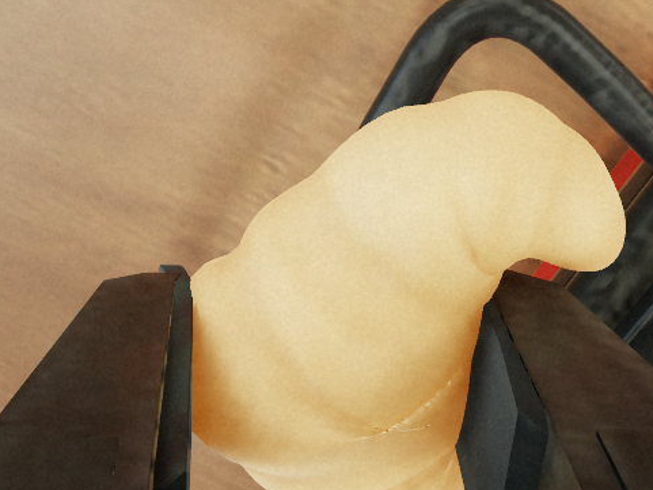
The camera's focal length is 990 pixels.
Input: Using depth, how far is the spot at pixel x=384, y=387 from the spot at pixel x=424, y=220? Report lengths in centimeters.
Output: 1.9 cm
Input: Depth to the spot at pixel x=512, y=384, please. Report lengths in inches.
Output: 3.7 in
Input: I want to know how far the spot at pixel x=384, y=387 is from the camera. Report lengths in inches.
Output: 4.1 in
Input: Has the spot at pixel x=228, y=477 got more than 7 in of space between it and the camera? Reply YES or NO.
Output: YES
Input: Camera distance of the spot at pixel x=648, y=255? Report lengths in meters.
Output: 0.185 m
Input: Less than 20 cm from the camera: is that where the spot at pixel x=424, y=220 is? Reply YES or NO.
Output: YES
